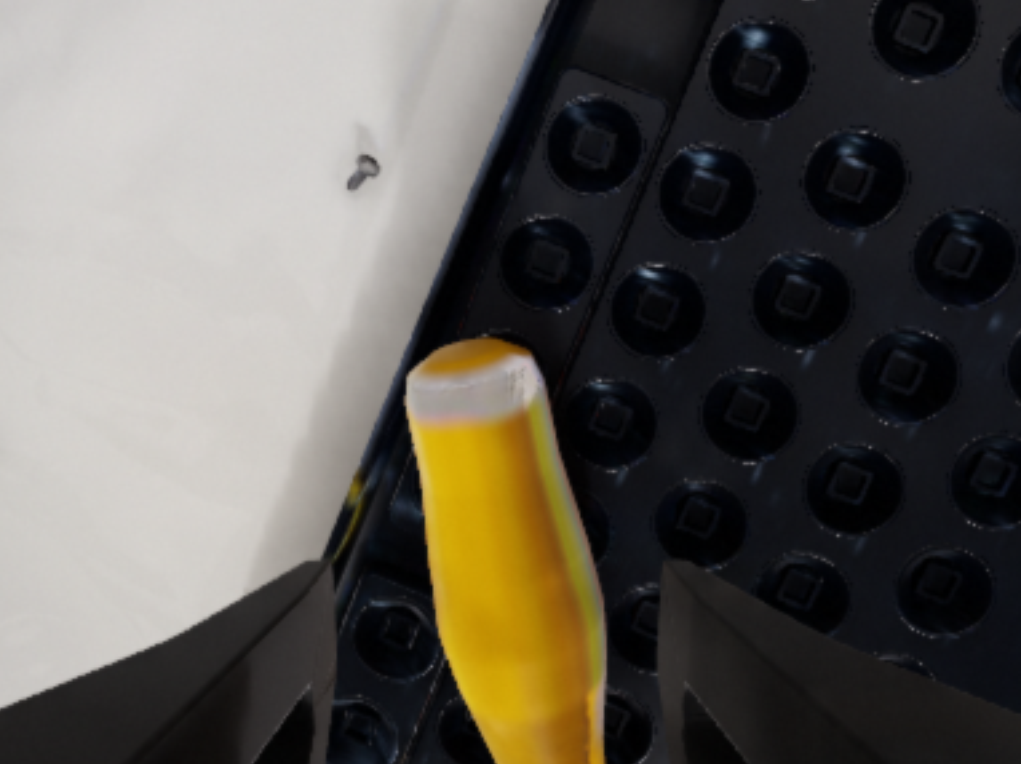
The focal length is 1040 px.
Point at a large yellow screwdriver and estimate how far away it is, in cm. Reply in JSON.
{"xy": [503, 626], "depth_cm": 14.2}
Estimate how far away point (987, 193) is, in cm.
14.9
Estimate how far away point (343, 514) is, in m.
0.168
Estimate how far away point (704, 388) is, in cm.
15.9
